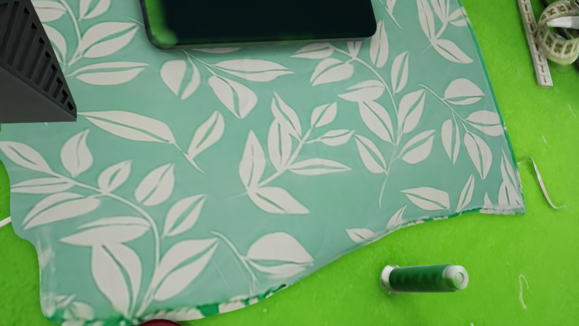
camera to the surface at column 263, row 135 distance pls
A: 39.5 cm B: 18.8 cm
A

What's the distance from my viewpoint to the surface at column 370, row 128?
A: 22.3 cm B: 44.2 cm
B

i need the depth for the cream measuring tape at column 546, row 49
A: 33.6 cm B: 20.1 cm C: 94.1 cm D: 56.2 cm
D

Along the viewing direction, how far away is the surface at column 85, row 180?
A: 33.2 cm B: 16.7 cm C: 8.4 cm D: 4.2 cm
A

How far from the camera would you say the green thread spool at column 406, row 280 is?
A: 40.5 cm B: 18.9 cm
A

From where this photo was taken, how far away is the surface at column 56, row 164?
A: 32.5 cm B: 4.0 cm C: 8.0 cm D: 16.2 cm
A

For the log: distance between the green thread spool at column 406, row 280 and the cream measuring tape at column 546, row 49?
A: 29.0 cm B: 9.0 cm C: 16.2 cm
A

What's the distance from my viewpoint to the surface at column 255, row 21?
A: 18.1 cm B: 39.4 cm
B

